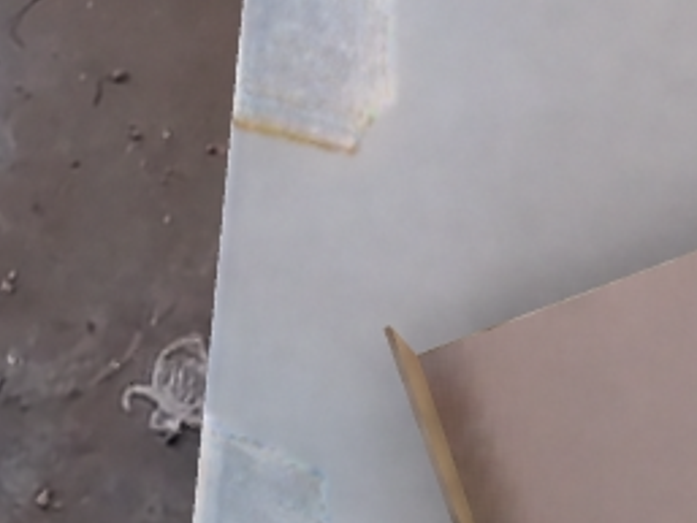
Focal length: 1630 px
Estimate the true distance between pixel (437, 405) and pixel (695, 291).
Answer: 0.043 metres
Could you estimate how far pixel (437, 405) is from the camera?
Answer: 0.249 metres
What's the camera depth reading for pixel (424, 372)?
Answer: 0.250 metres
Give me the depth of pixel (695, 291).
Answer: 0.242 metres
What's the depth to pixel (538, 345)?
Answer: 0.247 metres
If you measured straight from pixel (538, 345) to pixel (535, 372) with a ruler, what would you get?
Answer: 0.004 metres
